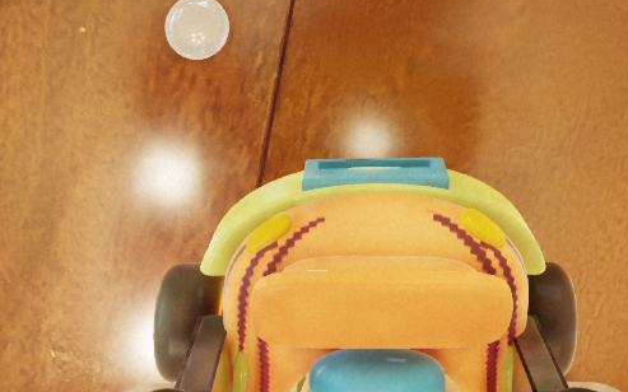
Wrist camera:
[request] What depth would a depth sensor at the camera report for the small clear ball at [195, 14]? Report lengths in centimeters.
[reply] 27.9 centimetres
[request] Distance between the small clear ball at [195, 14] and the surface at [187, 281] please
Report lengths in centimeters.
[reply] 9.7 centimetres
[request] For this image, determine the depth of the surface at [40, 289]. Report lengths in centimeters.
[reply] 31.7 centimetres
